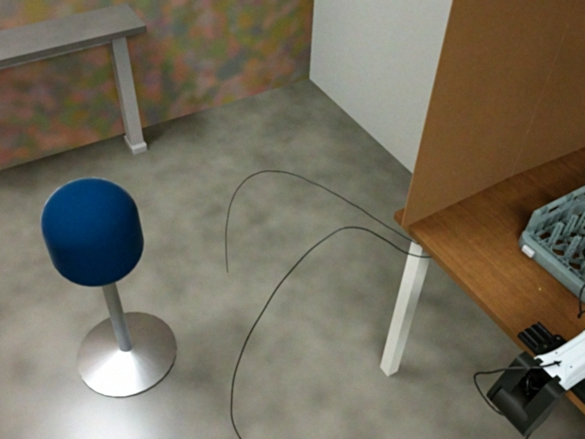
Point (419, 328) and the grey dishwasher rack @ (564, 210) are 0.82 m apart.
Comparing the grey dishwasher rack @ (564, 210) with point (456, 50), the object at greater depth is the grey dishwasher rack @ (564, 210).
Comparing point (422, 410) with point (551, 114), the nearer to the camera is point (551, 114).
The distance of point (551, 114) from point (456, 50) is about 0.53 m.
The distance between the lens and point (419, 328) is 2.27 m.
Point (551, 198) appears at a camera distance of 1.71 m.
